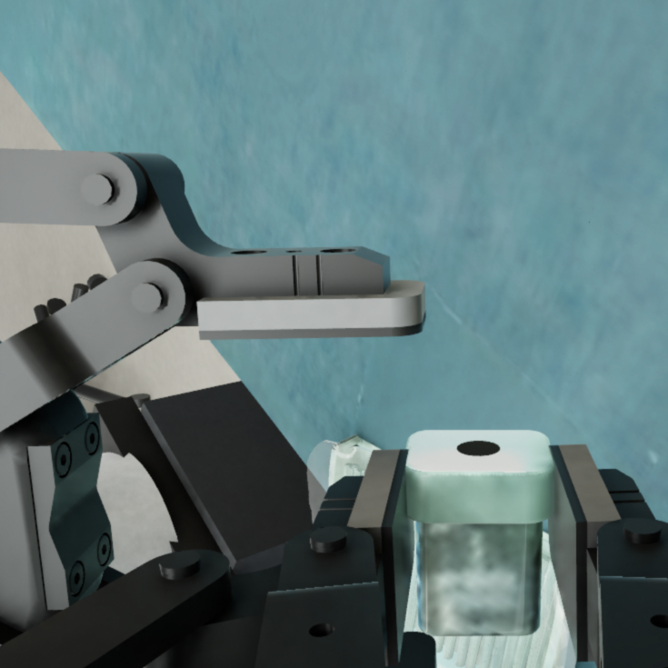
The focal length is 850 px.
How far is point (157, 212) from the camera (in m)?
0.14
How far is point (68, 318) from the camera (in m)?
0.14
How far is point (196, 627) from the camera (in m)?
0.10
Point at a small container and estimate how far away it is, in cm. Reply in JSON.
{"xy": [460, 573], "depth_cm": 14.9}
